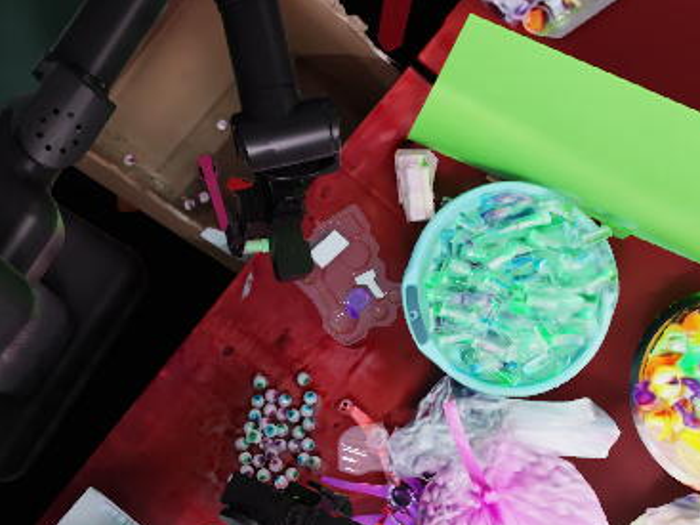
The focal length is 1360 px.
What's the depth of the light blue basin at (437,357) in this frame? about 1.95 metres
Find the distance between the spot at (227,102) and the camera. about 2.48 metres
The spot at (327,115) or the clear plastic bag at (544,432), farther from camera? the clear plastic bag at (544,432)
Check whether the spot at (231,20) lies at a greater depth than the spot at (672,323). no
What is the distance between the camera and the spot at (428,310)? about 1.98 metres
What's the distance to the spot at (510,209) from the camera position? about 1.98 metres
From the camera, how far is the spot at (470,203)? about 2.00 metres
